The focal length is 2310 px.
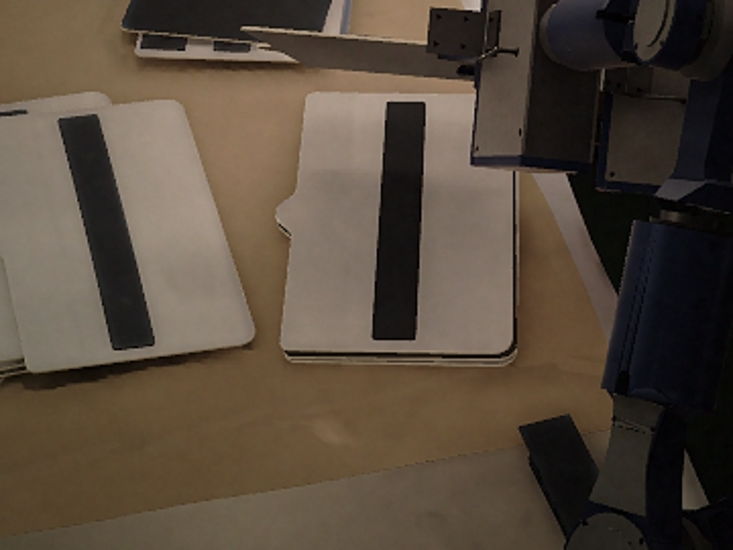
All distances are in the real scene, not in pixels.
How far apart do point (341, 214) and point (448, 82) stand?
0.609 ft

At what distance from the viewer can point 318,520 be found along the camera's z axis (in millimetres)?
1491

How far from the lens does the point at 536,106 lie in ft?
4.222

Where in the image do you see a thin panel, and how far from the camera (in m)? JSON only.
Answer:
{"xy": [336, 51], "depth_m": 1.572}

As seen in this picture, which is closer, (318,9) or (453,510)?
(453,510)

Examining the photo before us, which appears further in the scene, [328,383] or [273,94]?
[273,94]

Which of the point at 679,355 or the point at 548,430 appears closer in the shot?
the point at 679,355

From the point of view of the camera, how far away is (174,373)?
1590mm

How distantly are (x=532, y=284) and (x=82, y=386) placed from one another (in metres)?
0.327

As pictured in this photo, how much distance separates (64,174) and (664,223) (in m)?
0.682

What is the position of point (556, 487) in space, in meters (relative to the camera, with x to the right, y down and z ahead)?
(0.123, 0.137, 1.489)

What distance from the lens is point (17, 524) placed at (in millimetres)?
1494

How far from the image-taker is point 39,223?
168.6 centimetres

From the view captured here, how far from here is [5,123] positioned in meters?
1.771

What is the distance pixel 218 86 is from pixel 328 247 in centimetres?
21.9

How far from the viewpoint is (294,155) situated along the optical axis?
175.6 cm

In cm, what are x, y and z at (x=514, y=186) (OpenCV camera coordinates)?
(11.0, -6.6, 171.4)

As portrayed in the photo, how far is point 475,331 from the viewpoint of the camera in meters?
1.600
